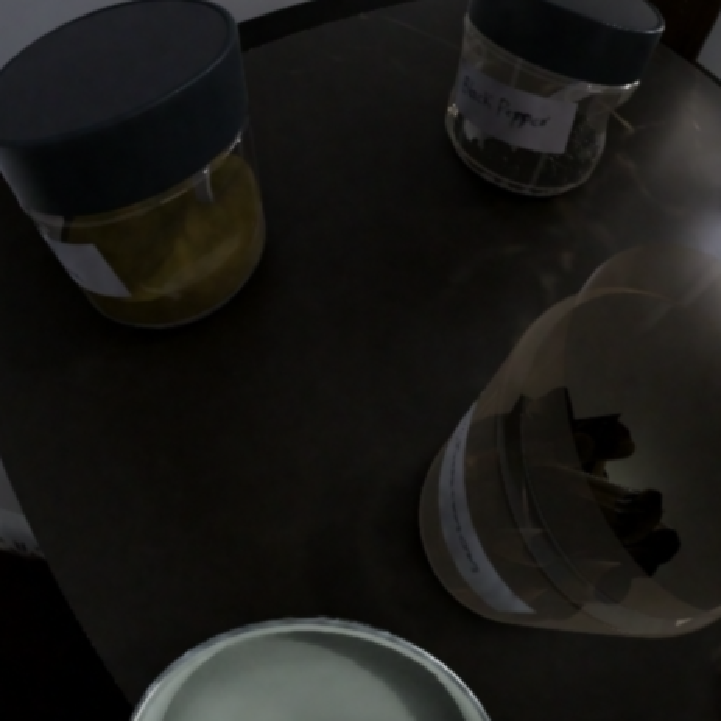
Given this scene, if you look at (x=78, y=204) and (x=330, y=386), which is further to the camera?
(x=330, y=386)

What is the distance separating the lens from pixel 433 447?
0.184 m

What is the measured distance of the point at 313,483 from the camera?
0.576 feet

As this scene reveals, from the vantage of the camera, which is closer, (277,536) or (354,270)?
(277,536)

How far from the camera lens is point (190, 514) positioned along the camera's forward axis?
0.549 feet

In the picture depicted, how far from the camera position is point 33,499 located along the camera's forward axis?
164 mm

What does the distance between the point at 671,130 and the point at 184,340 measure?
351 millimetres

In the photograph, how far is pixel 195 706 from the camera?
0.089 meters

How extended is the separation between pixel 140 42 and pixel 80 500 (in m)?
0.161

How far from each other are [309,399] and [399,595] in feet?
0.259

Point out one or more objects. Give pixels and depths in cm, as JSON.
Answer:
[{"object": "cinnamon jar", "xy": [575, 458], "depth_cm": 6.9}, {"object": "black pepper jar", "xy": [527, 111], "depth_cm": 19.5}, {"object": "coriander powder jar", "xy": [125, 253], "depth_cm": 14.7}]

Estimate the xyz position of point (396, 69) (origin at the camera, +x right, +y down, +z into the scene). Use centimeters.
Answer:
(2.5, -18.8, 29.1)

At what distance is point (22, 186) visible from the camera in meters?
0.117

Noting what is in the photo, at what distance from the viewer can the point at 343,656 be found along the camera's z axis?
9.6 cm

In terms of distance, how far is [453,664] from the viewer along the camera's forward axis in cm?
15.0

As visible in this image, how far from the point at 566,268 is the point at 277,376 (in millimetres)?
142

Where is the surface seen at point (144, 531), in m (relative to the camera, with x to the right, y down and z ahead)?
(-0.078, 0.061, 0.163)
